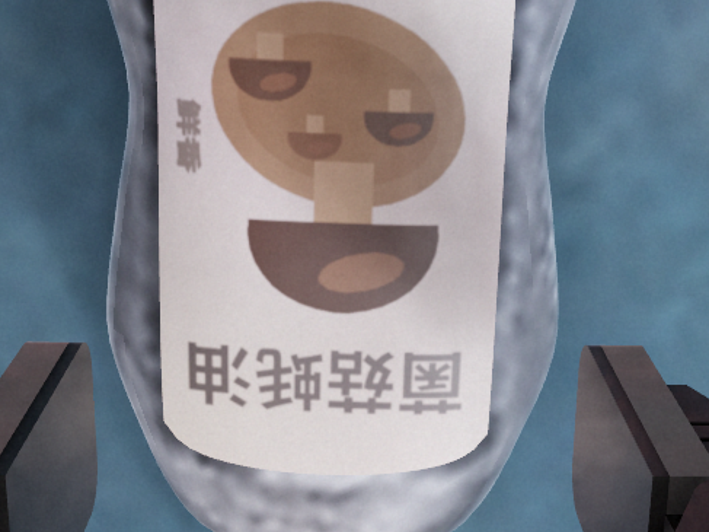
[request] The spot at x=66, y=408 is how far from the camera?
[reply] The estimated depth of the spot at x=66, y=408 from the camera is 14.3 centimeters.
[request] Straight-line distance, the spot at x=321, y=48 to the spot at x=280, y=99?
[reply] The actual distance between the spot at x=321, y=48 and the spot at x=280, y=99 is close to 0.9 centimeters.
[request] In the actual world, the spot at x=370, y=360 is how far from the spot at x=468, y=38?
[reply] The distance separating the spot at x=370, y=360 and the spot at x=468, y=38 is roughly 4.6 centimeters.
[request] What's the depth of the spot at x=468, y=38 in this frame?
[reply] The spot at x=468, y=38 appears at a camera distance of 16.6 centimeters.
[request] Give me the range from the camera to the spot at x=280, y=99.
[reply] The picture puts the spot at x=280, y=99 at a depth of 16.8 centimeters.
